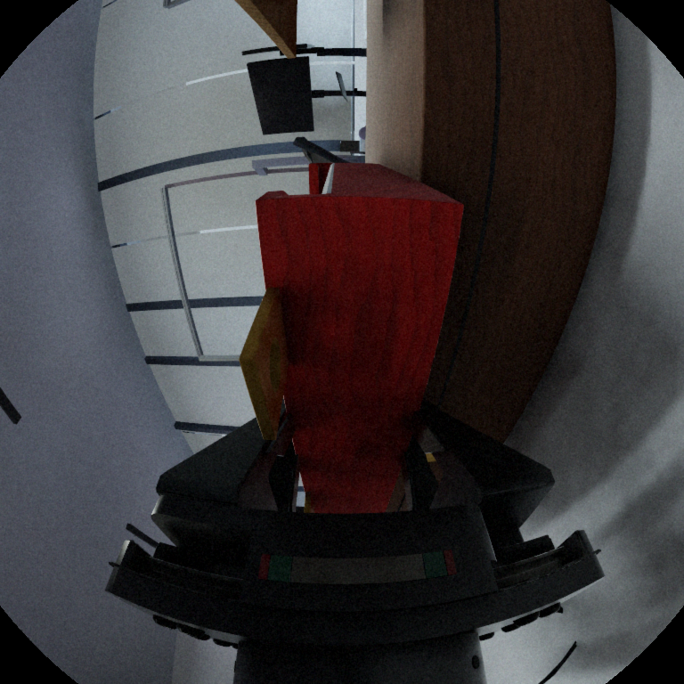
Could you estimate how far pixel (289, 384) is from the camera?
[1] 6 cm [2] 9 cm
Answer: 2
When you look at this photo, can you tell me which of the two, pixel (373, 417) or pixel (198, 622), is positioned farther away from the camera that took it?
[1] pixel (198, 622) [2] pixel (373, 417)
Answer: 2
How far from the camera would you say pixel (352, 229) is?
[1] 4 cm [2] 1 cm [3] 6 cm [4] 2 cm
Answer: 3
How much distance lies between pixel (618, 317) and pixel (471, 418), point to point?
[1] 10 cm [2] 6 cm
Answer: 1
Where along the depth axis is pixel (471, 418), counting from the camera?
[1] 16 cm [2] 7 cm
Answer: 1
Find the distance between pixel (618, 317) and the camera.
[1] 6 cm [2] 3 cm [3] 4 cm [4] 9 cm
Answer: 4
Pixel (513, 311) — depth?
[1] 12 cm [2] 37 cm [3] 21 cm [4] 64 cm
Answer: 1
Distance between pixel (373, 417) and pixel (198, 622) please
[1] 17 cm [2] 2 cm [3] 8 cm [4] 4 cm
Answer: 3
